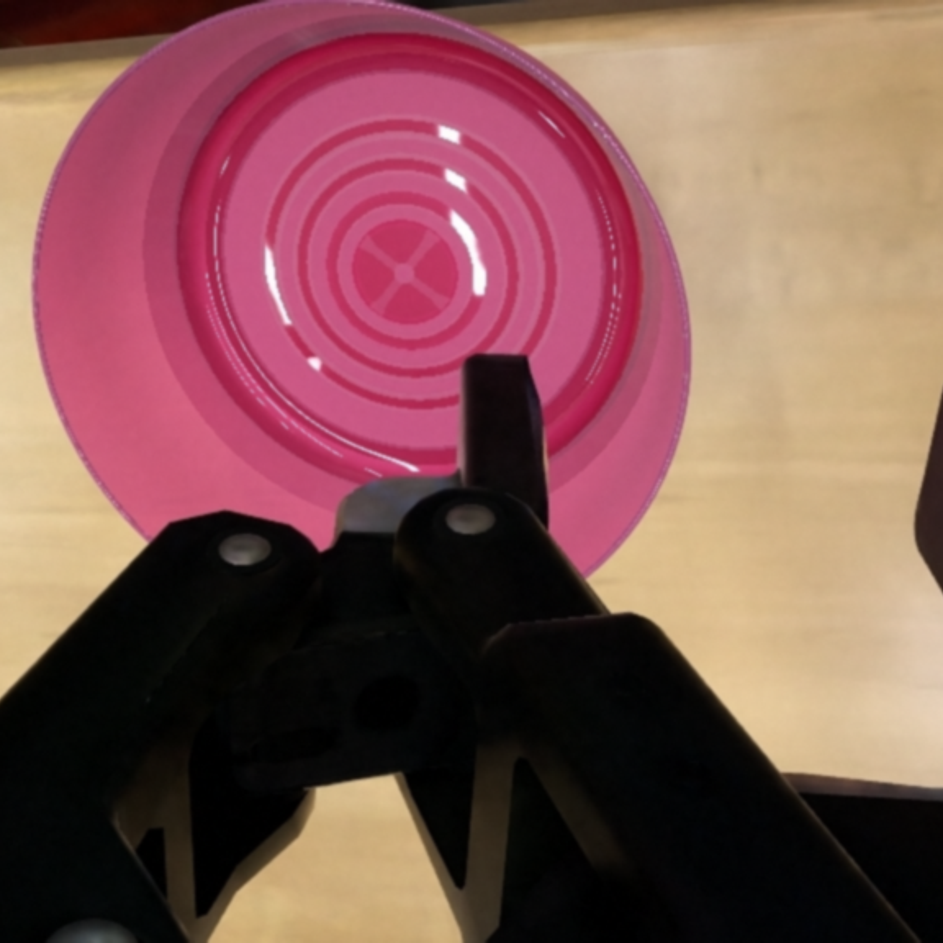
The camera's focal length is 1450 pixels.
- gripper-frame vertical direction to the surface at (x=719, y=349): down
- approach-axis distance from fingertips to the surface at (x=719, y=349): 113mm
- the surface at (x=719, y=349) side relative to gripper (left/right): right
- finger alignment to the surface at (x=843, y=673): right 56mm, down 105mm
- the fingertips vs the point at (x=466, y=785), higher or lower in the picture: higher
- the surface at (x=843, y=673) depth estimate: 304mm
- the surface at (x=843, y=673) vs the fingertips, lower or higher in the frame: lower
